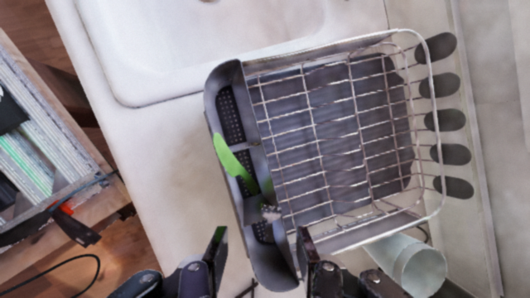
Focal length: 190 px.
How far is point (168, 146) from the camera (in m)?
0.35
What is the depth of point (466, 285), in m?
0.46
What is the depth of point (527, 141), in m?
0.29
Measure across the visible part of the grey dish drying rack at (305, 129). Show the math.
Real size ≈ 33.5 cm
Opposite edges: (346, 38), (390, 235)
Size in pixels = √((390 − 346)² + (235 − 38)²) = 202 px
